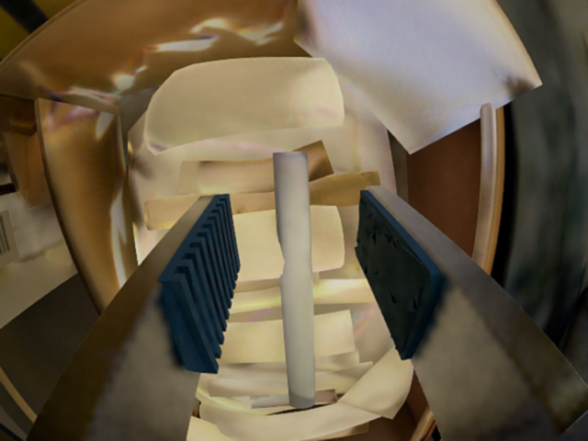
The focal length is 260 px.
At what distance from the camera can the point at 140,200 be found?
0.147 m

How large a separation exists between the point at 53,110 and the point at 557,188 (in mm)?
297

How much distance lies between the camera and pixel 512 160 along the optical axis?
0.323 feet

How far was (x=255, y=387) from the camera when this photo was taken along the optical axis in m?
0.154

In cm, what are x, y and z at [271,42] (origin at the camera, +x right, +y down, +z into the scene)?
(-1.5, -12.2, 15.1)

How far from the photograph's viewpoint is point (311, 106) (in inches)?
3.83

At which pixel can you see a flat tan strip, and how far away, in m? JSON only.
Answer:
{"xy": [241, 171], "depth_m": 0.122}

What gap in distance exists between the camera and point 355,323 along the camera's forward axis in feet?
0.521

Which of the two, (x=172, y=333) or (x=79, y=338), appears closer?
(x=172, y=333)

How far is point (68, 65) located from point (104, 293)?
0.451 ft

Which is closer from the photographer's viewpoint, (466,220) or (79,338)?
(466,220)

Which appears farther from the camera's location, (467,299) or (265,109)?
(265,109)

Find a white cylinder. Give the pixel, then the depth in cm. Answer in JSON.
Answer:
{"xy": [301, 378], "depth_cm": 13.2}

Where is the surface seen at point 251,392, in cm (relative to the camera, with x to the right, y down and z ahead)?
(-3.0, 12.0, 15.3)

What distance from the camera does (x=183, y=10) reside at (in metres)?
0.090

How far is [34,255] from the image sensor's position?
577 millimetres

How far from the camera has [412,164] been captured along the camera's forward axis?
0.186m

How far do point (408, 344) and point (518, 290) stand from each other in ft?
0.465

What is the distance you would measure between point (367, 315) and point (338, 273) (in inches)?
1.42
